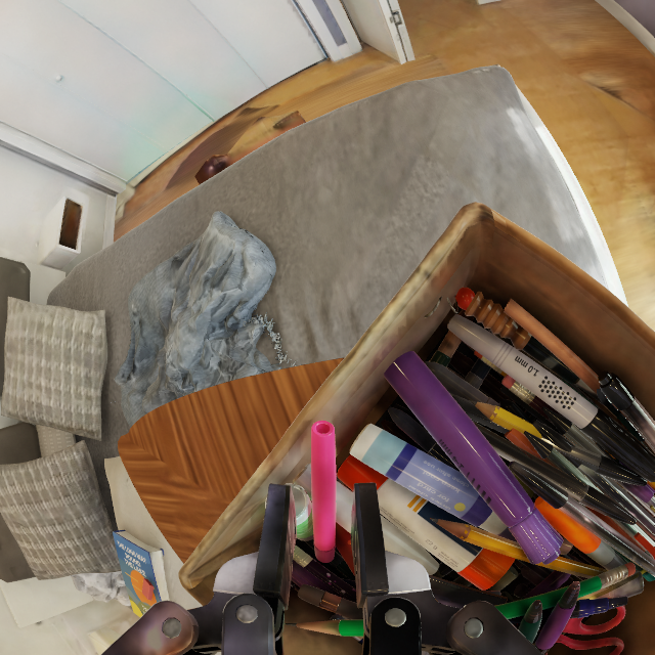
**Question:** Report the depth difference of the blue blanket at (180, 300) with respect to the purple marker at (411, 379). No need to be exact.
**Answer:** Around 69 cm.

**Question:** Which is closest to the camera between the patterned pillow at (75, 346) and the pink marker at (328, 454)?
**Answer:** The pink marker.

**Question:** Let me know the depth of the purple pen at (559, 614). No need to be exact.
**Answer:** Around 9 cm.

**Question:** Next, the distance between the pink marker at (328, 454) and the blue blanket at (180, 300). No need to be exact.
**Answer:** Around 84 cm.

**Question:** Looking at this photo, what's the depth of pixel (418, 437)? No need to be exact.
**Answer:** Around 16 cm.

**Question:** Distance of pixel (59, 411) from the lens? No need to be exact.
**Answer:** Around 88 cm.

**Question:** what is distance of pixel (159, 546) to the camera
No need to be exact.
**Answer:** Around 55 cm.

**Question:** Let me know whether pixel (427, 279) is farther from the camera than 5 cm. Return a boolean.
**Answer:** True

